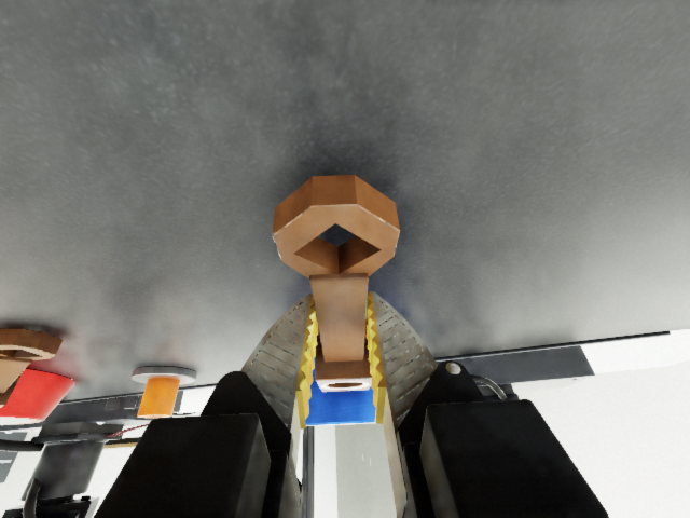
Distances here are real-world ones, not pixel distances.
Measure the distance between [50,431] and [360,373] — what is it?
508 millimetres

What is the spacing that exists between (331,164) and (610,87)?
0.07 meters

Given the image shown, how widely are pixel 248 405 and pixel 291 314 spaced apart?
3.6 centimetres

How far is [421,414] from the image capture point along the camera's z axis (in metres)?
0.06

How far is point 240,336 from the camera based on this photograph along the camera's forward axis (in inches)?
8.26

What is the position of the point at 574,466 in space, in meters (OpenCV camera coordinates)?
(0.029, 0.027, 0.036)

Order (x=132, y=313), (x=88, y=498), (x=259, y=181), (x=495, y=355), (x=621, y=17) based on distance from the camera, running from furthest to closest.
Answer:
(x=88, y=498), (x=495, y=355), (x=132, y=313), (x=259, y=181), (x=621, y=17)

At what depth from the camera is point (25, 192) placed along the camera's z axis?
0.09m

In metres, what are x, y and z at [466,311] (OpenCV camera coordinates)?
(0.082, 0.035, 0.191)

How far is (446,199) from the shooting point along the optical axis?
10.0 centimetres

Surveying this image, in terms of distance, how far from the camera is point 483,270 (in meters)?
0.14

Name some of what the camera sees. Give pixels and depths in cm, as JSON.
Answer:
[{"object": "handle", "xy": [337, 331], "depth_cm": 11.0}, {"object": "holder", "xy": [159, 383], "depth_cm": 26.7}]

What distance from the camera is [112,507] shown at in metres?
0.03

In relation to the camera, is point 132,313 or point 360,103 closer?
point 360,103

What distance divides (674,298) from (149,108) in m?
0.30

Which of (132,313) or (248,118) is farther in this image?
(132,313)

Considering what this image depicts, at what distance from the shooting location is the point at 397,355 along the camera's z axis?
79 millimetres

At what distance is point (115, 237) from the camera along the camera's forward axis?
10.8 cm
